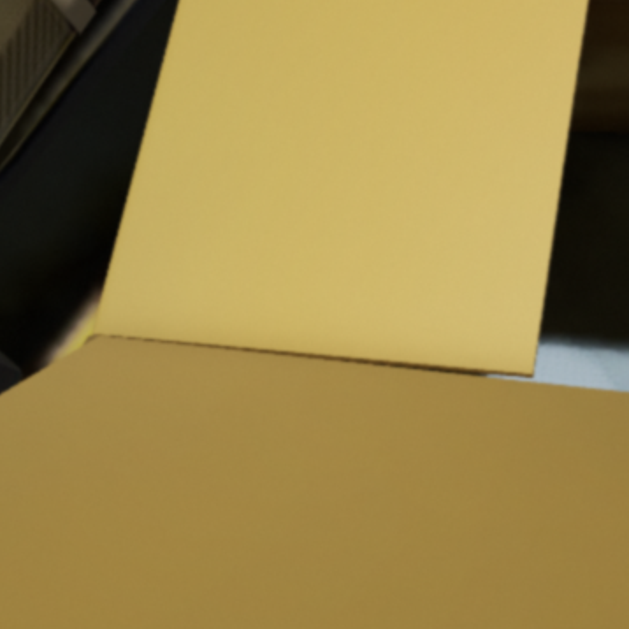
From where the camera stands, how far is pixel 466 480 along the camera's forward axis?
198 mm

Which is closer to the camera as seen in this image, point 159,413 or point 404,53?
point 159,413

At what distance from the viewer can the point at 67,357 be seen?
0.274m

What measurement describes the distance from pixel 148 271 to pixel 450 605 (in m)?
0.169

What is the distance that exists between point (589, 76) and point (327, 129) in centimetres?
32.3

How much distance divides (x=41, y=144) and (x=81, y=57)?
57 millimetres

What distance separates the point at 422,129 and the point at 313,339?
72 mm

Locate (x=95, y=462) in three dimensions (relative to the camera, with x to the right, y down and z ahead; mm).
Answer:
(-49, 34, 213)

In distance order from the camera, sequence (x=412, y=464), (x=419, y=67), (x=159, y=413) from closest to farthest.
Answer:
(x=412, y=464), (x=159, y=413), (x=419, y=67)

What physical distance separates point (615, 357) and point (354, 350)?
1.125 feet

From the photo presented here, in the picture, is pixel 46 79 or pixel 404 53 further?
pixel 46 79

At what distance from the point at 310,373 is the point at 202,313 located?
0.157 ft

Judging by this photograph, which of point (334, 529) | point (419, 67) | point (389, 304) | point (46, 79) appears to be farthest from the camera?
point (46, 79)

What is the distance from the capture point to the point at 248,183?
11.73 inches

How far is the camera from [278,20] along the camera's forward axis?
31.6cm

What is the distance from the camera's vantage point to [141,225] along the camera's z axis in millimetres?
304

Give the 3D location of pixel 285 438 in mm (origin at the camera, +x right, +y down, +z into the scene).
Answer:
(-7, 29, 220)

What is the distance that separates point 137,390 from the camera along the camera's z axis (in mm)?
250

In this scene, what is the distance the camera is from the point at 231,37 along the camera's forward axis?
319 mm

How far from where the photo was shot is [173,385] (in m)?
0.252

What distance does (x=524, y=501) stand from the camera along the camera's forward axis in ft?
0.621

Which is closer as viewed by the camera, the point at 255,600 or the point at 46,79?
the point at 255,600

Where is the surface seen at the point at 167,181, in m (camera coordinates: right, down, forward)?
(-0.046, -0.042, 0.307)
